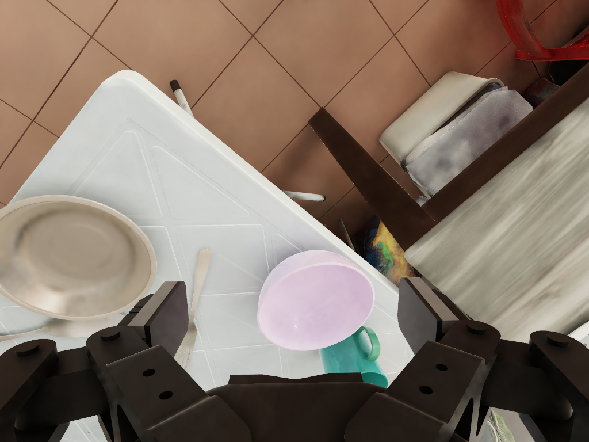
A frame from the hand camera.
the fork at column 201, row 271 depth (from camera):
46 centimetres
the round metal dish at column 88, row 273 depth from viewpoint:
43 centimetres
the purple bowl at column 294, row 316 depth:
51 centimetres
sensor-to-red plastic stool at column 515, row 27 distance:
102 centimetres
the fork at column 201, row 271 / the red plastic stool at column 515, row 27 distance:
111 centimetres
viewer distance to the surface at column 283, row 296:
51 centimetres
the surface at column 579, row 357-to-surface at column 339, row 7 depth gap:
93 centimetres
